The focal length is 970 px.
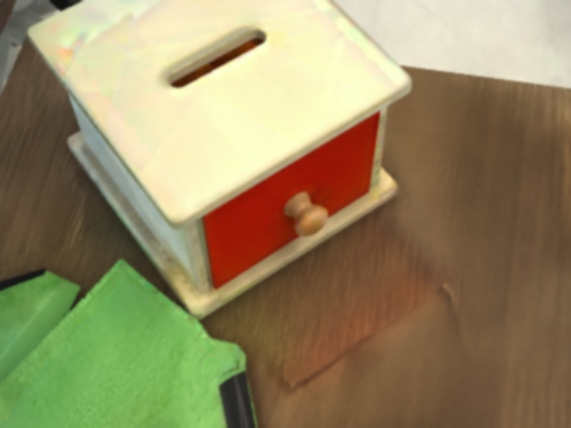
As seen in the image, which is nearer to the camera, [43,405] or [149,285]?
[43,405]

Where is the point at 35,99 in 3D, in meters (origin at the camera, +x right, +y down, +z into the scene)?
(-0.164, -0.075, 0.642)

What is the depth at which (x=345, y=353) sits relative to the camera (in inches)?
21.37

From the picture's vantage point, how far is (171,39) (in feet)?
1.712

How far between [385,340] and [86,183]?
0.690 feet

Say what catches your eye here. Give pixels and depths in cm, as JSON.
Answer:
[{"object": "wooden box", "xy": [217, 205], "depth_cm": 47.3}]

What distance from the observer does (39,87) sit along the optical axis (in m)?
0.647

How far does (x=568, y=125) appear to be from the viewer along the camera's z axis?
2.038ft

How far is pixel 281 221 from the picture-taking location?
21.29 inches

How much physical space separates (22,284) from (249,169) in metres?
0.171

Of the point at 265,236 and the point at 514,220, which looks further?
the point at 514,220

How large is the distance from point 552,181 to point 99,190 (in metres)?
0.281

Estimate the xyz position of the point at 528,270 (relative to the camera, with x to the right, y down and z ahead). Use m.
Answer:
(0.143, 0.033, 0.567)

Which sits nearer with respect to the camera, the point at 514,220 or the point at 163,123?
the point at 163,123

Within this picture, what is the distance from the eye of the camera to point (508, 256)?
57.2 centimetres

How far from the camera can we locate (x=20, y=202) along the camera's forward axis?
0.600 meters

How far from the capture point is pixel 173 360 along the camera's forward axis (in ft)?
1.758
